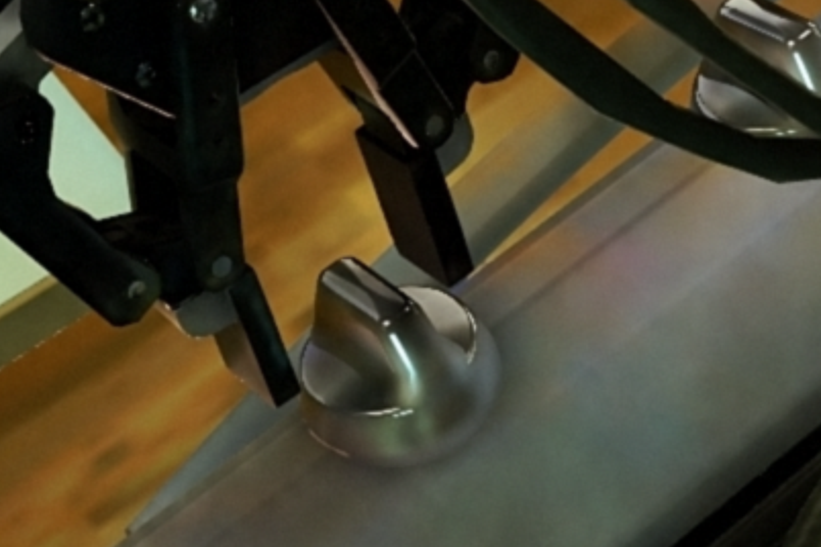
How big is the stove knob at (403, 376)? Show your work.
Actual span ≈ 4.9 cm
Edge pixels: (306, 341), (494, 409)
Span in pixels = √((494 - 306)² + (409 - 341)²) = 200 px
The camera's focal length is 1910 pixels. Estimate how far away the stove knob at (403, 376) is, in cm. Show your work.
Distance from the camera = focal length × actual span / span in pixels = 1910 × 4.9 / 200 = 46.8 cm
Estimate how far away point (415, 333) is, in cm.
43.2
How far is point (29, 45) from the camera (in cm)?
34.3
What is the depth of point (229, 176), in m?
0.371
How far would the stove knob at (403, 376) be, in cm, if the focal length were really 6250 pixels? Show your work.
Distance from the camera = focal length × actual span / span in pixels = 6250 × 4.9 / 200 = 153.1 cm
